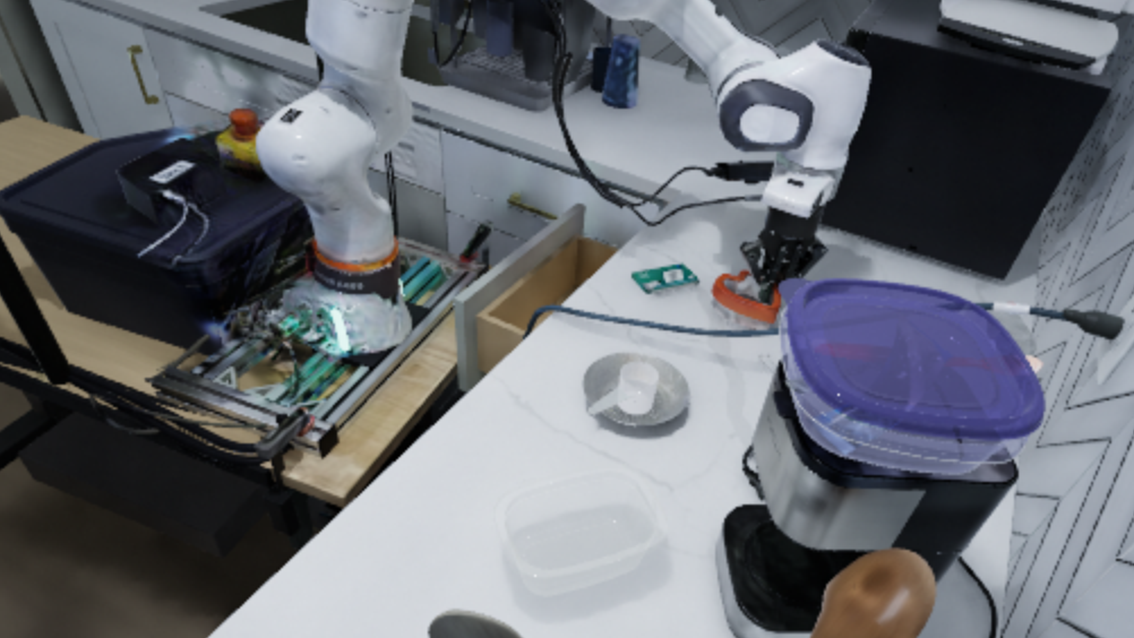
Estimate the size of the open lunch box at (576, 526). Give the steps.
Actual size ≈ 15.7 cm
Opposite edges: (504, 550), (658, 499)
Apparent size = √((658 − 504)² + (550 − 499)²) = 162 px
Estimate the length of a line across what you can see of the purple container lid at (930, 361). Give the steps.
Actual size ≈ 17.1 cm
Opposite edges: (790, 344), (1036, 374)
Apparent size = √((1036 − 790)² + (374 − 344)²) = 248 px
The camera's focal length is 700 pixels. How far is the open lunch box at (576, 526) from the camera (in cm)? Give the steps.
Distance from the camera = focal length × actual size / apparent size = 700 × 15.7 / 162 = 67.8 cm
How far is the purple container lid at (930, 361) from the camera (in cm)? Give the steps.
Distance from the camera = focal length × actual size / apparent size = 700 × 17.1 / 248 = 48.3 cm
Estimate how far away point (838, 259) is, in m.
1.20
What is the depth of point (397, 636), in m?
0.63
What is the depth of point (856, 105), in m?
0.83
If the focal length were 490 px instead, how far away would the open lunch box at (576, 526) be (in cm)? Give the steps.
Distance from the camera = focal length × actual size / apparent size = 490 × 15.7 / 162 = 47.5 cm
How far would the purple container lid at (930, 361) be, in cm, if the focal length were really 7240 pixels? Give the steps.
Distance from the camera = focal length × actual size / apparent size = 7240 × 17.1 / 248 = 499.2 cm
